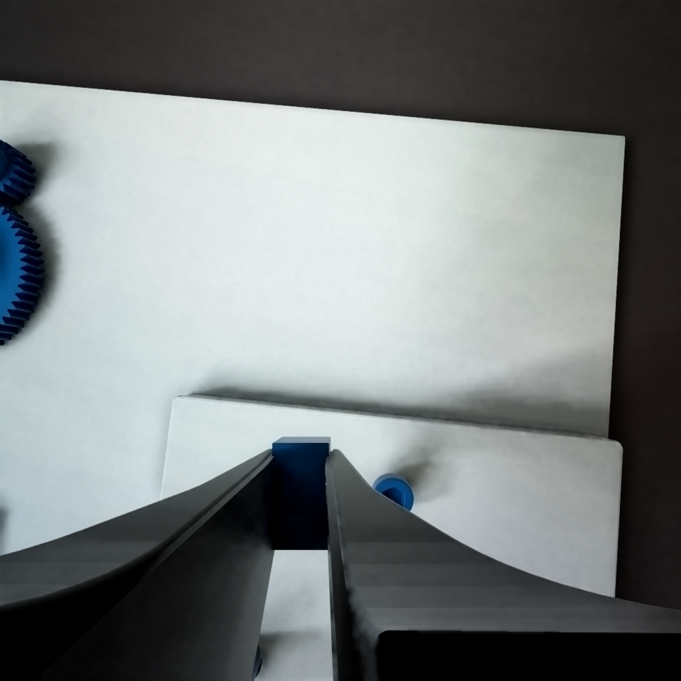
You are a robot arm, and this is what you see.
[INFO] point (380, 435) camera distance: 15.4 cm
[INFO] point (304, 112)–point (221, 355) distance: 9.7 cm
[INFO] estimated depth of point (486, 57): 18.5 cm
